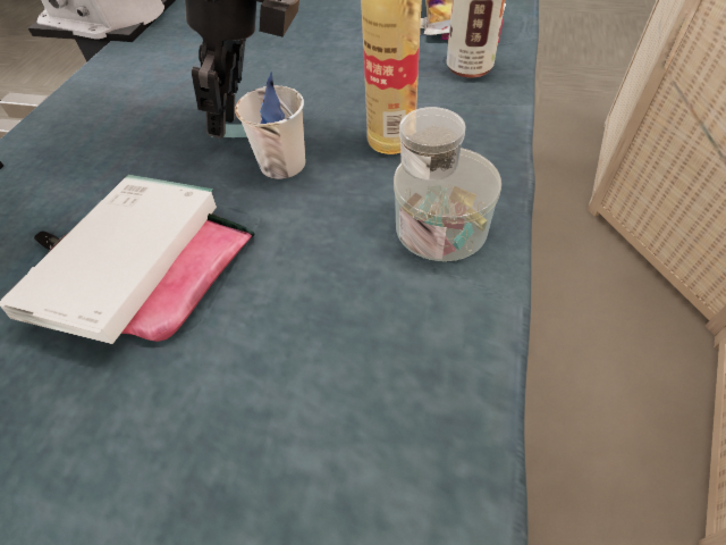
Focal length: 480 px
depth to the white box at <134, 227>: 48.7 centimetres.
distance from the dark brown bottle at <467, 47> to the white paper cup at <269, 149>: 32.5 centimetres.
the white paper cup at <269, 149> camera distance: 53.9 centimetres.
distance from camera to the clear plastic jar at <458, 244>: 46.5 centimetres.
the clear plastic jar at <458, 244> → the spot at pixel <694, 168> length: 99.8 centimetres.
